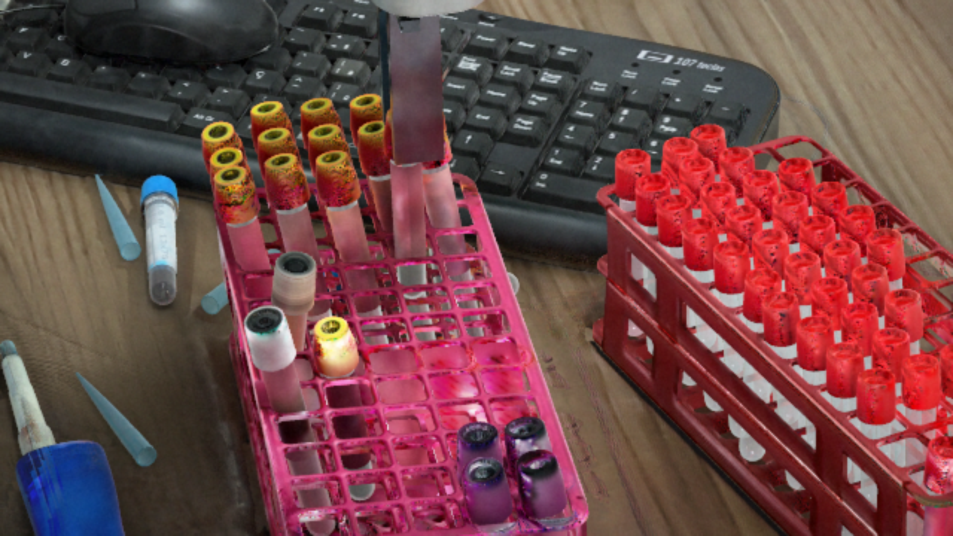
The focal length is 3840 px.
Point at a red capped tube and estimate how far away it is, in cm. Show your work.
Location: (882, 396)
Opposite edges: (856, 403), (896, 403)
Apparent span = 896 - 856 = 40 px
Physical span ≈ 1.4 cm
Depth = focal length · physical span / apparent span = 3840 · 1.4 / 40 = 134.4 cm
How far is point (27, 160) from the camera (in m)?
1.694
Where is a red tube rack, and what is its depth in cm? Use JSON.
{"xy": [801, 463], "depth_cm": 145.0}
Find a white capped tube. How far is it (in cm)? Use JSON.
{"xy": [289, 402], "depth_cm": 141.0}
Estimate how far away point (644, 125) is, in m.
1.679
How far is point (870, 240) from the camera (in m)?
1.488
